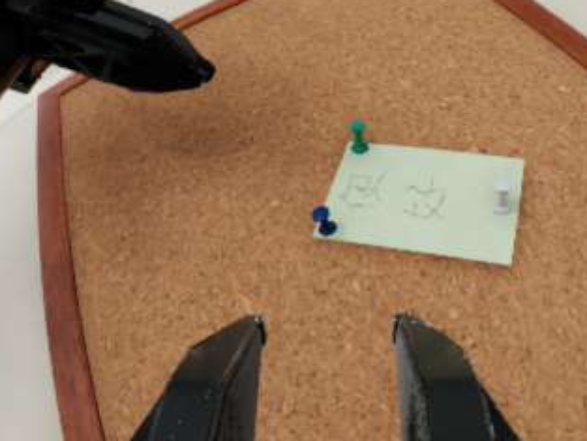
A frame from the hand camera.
<question>Check whether the green note at (441, 216) lies at a greater depth than the spot at pixel (74, 154).</question>
<answer>Nope.</answer>
<question>Which is at less depth: the spot at pixel (40, 160) or the spot at pixel (336, 271)?</question>
<answer>spot at pixel (336, 271)</answer>
<question>How far away does the spot at pixel (83, 323) sit from the point where this was shot? I need it in centimetres. Just the number.</question>
<answer>21</answer>
<question>Looking at this photo, would you say the spot at pixel (454, 250) is nearer to the camera than the spot at pixel (351, 158)?</question>
<answer>Yep.</answer>
